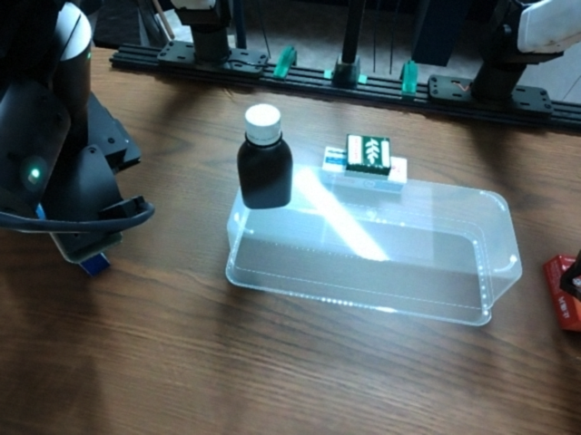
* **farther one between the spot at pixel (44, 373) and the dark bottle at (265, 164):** the spot at pixel (44, 373)
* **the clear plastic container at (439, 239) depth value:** 362 millimetres
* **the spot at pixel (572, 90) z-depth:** 1351 millimetres
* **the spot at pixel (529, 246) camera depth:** 475 millimetres
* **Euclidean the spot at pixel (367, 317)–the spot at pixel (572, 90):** 1481 millimetres
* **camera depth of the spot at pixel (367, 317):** 415 millimetres
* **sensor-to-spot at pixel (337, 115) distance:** 629 millimetres
